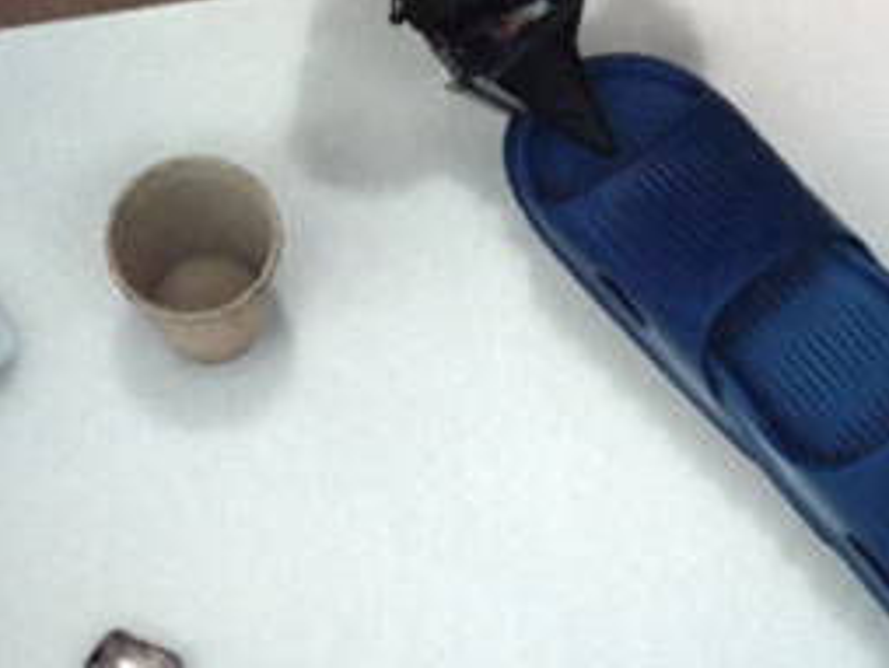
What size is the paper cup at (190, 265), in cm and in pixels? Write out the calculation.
Actual size ≈ 8.0 cm
Opposite edges: (139, 307), (272, 198)
Size in pixels = √((272 − 139)² + (307 − 198)²) = 172 px
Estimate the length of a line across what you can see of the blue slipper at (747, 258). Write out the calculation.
Actual size ≈ 10.8 cm
Opposite edges: (647, 353), (815, 195)
Size in pixels = √((815 − 647)² + (353 − 195)²) = 231 px
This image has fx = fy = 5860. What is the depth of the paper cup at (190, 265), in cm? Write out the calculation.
Depth = focal length × actual size / size in pixels = 5860 × 8.0 / 172 = 272.6 cm
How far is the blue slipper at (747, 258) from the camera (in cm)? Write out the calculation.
Depth = focal length × actual size / size in pixels = 5860 × 10.8 / 231 = 274.0 cm
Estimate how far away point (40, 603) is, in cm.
274.7
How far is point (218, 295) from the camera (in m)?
2.806
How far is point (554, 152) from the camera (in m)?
2.725
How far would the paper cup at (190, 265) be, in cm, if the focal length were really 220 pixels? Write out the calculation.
Depth = focal length × actual size / size in pixels = 220 × 8.0 / 172 = 10.2 cm
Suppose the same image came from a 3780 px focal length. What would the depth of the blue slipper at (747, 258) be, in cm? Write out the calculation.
Depth = focal length × actual size / size in pixels = 3780 × 10.8 / 231 = 176.7 cm
